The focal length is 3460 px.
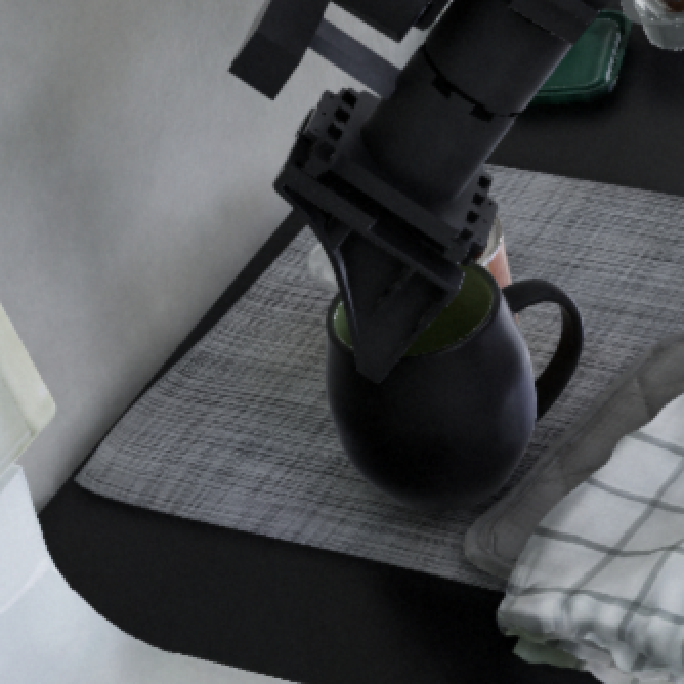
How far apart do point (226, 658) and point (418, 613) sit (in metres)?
0.10

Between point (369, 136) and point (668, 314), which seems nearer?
point (369, 136)

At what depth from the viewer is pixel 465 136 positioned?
1604mm

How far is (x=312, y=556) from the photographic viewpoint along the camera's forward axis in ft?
5.79

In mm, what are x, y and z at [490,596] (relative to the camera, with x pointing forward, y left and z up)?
(1713, -74, -126)

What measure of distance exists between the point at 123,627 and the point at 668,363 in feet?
1.04

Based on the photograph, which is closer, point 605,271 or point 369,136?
point 369,136

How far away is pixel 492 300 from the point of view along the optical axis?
67.77 inches

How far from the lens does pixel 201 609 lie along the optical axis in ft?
5.74

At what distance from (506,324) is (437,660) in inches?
6.79

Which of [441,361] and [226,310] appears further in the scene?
[226,310]

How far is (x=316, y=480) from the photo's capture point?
181.0cm

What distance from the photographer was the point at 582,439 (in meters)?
1.78

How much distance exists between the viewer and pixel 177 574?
5.821ft

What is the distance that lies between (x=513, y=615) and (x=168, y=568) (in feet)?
0.68

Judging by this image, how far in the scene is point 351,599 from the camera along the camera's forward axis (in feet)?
5.68

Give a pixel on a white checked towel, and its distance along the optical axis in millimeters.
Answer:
[629, 566], 1654 millimeters

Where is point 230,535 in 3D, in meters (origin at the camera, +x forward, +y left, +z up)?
(1.791, 0.058, -0.100)
